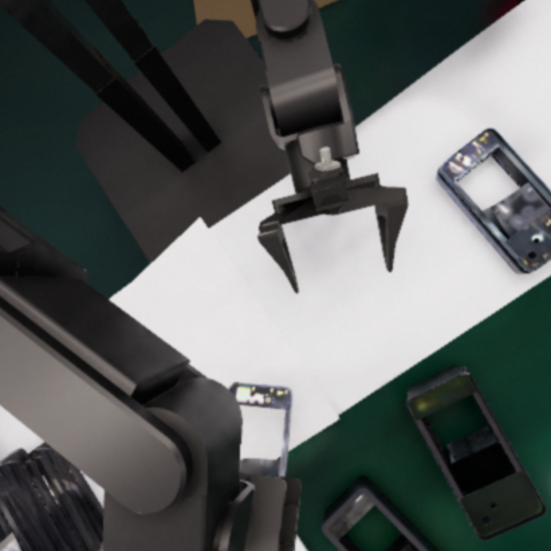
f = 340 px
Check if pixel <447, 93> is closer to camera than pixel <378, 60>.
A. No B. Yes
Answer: B.
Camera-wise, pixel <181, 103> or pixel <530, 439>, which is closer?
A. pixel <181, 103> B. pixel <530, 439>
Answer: B.
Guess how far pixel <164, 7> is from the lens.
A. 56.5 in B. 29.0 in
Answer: A.
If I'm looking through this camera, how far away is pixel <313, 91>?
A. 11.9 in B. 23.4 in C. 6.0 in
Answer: A.
